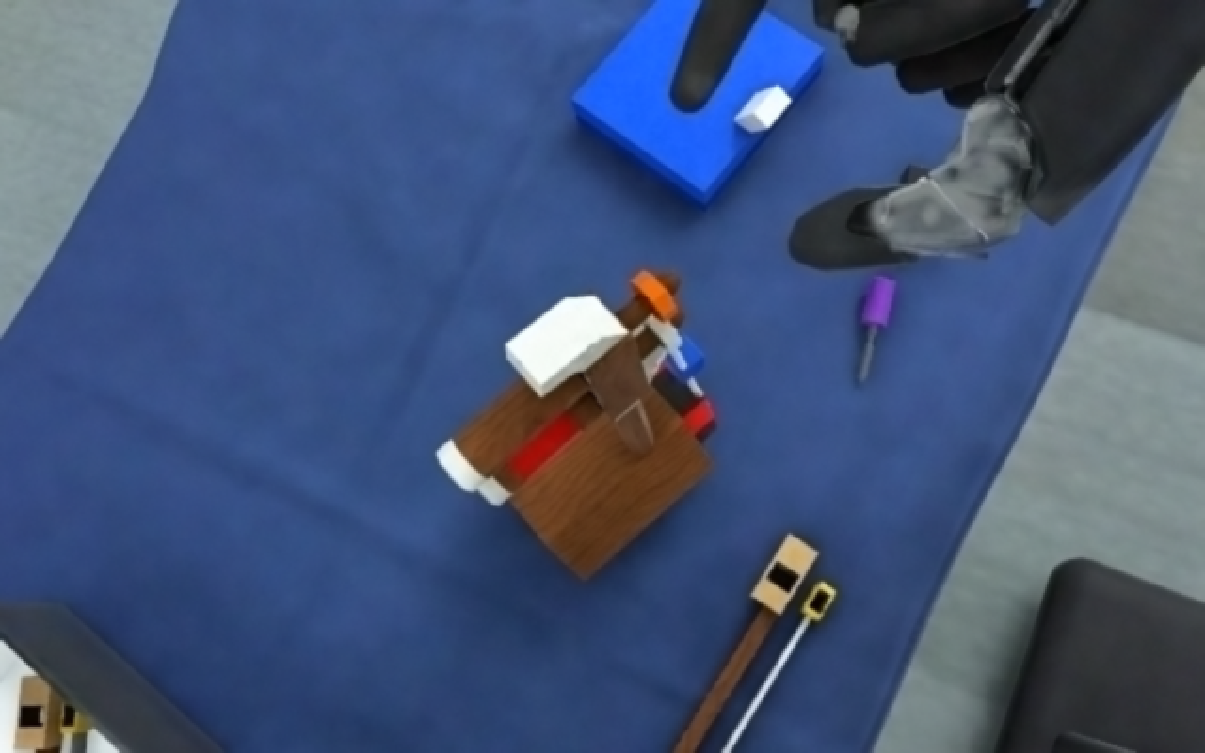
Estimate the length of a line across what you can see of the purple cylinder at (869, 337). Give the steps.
True size ≈ 5.9 cm
Endpoints: (860, 382), (883, 278)
Size in pixels = √((883 − 860)² + (382 − 278)²) = 107 px
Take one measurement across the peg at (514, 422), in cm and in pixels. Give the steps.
True size ≈ 1.7 cm
Endpoints: (495, 401), (530, 441)
Size in pixels = √((530 − 495)² + (441 − 401)²) = 53 px
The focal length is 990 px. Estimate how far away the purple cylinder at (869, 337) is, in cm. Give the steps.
Depth = focal length × true size ÷ size in pixels = 990 × 5.9 ÷ 107 = 54.6 cm
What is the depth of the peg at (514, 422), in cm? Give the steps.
Depth = focal length × true size ÷ size in pixels = 990 × 1.7 ÷ 53 = 31.8 cm
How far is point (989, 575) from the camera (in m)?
1.194
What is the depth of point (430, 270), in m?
0.599
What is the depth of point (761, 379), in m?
0.560
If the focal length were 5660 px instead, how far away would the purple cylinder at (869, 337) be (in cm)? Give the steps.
Depth = focal length × true size ÷ size in pixels = 5660 × 5.9 ÷ 107 = 312.1 cm
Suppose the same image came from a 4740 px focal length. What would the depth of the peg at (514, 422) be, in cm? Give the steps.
Depth = focal length × true size ÷ size in pixels = 4740 × 1.7 ÷ 53 = 152.0 cm
